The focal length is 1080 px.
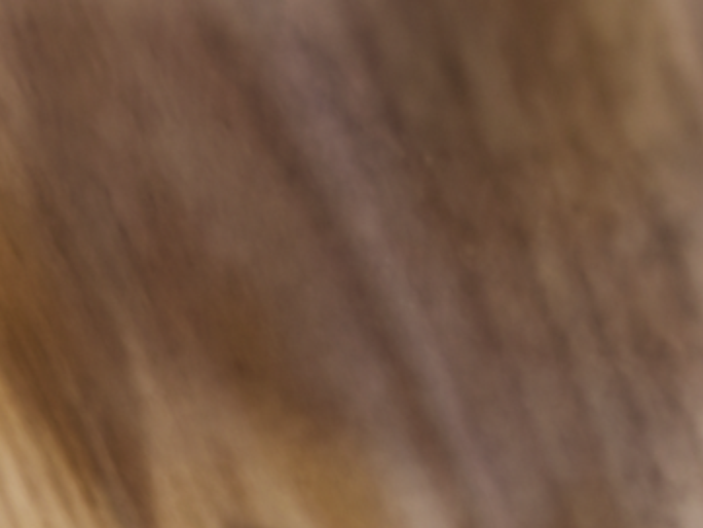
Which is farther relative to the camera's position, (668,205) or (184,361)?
(184,361)

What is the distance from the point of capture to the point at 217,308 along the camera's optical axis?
0.485 ft

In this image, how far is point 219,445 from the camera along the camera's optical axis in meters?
0.16

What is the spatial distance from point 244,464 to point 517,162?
0.06 meters

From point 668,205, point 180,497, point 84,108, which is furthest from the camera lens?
point 180,497

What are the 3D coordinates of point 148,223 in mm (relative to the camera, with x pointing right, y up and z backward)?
(-28, 6, -146)

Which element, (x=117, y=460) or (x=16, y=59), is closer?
(x=16, y=59)

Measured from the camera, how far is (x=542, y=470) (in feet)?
0.46

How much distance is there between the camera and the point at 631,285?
125 mm

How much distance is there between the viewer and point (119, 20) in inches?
5.34

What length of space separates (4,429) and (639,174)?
0.11 meters

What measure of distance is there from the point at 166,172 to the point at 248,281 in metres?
0.02

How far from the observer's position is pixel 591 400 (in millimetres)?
133

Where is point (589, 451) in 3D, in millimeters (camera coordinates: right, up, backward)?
(29, -23, -136)

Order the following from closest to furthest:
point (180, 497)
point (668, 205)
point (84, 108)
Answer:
1. point (668, 205)
2. point (84, 108)
3. point (180, 497)

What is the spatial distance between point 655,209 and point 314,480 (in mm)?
62

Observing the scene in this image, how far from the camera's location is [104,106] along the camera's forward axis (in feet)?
0.46

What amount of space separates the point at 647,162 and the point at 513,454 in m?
0.04

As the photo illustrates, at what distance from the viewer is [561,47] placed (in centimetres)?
11.7

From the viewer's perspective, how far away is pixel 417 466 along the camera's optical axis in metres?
0.15

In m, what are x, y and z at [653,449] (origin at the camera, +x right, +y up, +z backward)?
(0.036, -0.022, -0.132)

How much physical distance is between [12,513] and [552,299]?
0.10 metres
